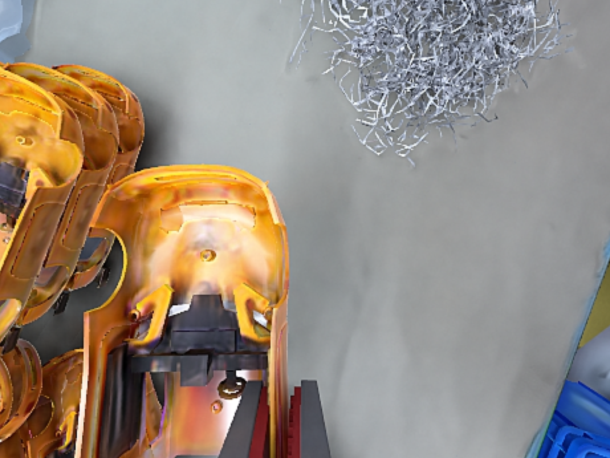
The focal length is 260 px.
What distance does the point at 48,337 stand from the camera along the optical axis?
7.68 inches

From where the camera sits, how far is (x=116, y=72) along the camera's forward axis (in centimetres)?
16.1

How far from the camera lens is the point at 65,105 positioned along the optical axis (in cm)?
10.6

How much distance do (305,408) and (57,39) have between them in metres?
0.253

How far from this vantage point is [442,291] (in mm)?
193

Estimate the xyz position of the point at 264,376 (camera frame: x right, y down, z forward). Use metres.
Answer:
(-0.014, 0.051, 0.094)

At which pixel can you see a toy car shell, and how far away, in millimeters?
[13,165], 117 millimeters

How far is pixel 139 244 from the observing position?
85 mm

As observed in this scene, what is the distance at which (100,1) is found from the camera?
0.152 meters

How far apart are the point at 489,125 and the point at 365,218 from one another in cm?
10.5

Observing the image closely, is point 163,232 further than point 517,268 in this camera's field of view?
No

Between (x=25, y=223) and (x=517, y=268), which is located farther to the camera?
(x=517, y=268)

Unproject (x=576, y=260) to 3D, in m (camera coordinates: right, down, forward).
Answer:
(0.196, 0.021, 0.190)

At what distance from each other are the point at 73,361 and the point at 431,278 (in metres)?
0.255

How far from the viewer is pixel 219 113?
16.7 cm

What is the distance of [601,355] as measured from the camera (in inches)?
39.14

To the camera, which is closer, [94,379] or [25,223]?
[94,379]

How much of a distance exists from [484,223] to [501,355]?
102 mm
